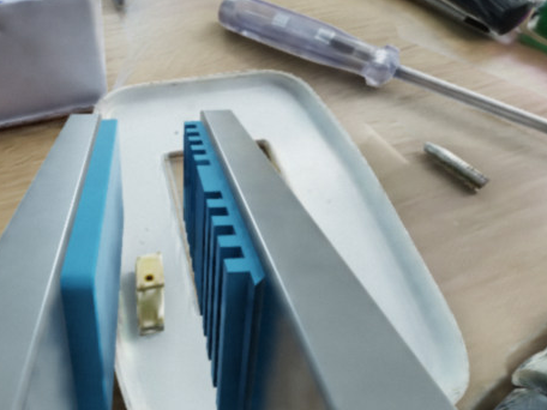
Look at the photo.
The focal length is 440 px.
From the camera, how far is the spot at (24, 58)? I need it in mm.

I'd estimate 126 millimetres.

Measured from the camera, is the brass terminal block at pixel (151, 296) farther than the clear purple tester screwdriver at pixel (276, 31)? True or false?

False

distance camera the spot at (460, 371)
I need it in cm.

Roughly 13 centimetres from the viewpoint.

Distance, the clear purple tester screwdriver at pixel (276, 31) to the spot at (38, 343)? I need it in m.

Straight line: 0.19 metres.

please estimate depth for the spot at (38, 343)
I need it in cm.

It's about 3 centimetres away.

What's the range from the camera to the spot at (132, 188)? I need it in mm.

Close to 140 millimetres.

